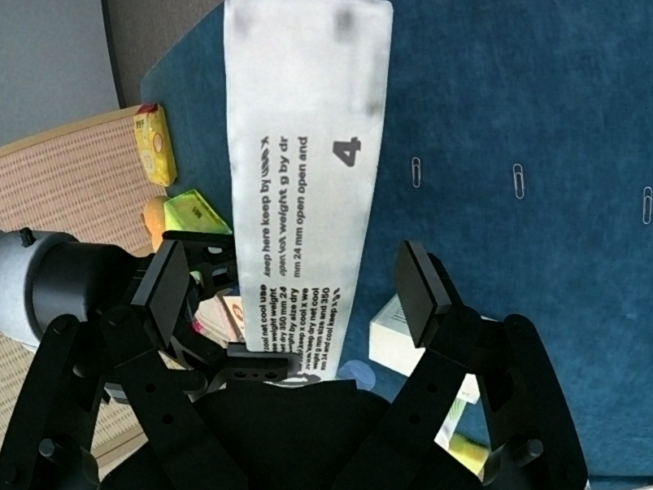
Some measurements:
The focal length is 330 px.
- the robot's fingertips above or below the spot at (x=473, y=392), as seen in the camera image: above
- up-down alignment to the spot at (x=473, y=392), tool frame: 18 cm down
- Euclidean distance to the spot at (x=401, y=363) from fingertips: 24 cm
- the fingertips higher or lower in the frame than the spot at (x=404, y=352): higher
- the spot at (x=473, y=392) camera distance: 23 cm
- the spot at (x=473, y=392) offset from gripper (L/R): 17 cm right
